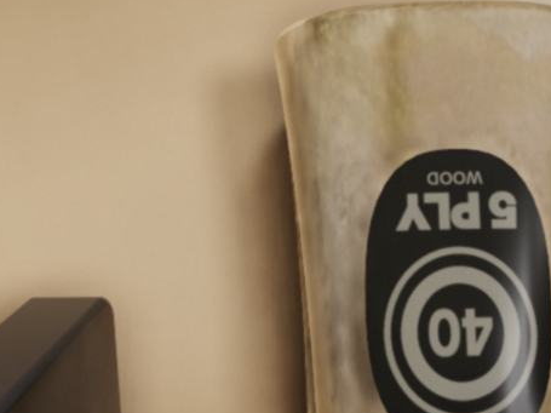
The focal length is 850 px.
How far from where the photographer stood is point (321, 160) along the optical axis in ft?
0.258

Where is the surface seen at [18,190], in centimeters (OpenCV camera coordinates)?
(-3.0, -0.2, 10.5)

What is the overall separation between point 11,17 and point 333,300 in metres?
0.060

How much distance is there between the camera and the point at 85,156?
105 millimetres

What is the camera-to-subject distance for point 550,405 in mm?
70

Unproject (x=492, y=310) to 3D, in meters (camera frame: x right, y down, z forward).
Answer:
(0.018, 0.009, 0.071)

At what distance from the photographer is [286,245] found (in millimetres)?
99

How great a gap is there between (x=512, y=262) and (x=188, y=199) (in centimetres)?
4.3

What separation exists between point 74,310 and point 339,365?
23 millimetres

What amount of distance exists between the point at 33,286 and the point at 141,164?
1.8 cm

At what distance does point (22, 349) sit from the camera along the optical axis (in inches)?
2.64

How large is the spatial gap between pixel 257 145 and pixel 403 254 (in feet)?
0.112

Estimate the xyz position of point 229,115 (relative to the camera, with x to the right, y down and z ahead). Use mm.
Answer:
(-5, -11, 104)

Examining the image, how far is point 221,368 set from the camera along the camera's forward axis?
97 millimetres

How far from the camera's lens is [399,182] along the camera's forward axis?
0.245 ft

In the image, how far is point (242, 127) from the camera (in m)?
0.103

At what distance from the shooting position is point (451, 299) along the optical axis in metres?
0.072

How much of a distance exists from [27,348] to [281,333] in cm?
3.6
